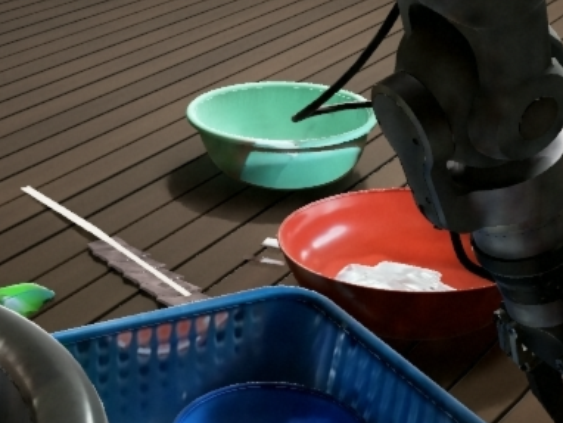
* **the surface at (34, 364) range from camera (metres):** 0.628
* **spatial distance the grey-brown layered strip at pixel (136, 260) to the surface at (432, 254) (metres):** 0.353
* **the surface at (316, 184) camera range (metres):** 1.596
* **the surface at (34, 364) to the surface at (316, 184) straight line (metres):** 0.993
